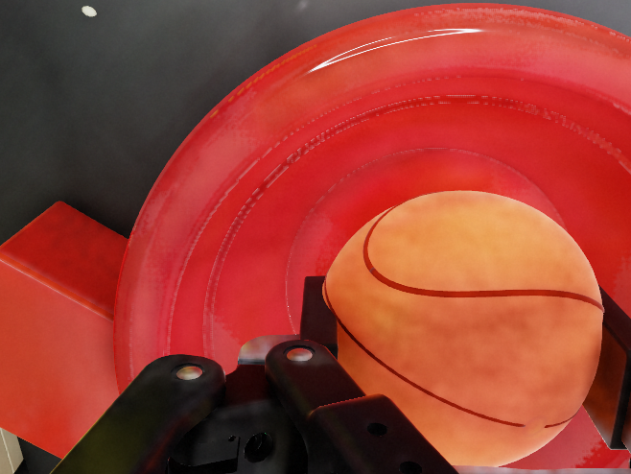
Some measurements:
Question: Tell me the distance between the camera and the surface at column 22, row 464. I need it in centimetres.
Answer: 25cm.

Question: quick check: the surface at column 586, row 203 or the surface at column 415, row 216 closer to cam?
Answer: The surface at column 415, row 216.

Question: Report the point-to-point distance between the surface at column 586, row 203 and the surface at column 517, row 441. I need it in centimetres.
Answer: 9cm.

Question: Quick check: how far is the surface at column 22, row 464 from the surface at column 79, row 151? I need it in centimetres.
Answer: 11cm.

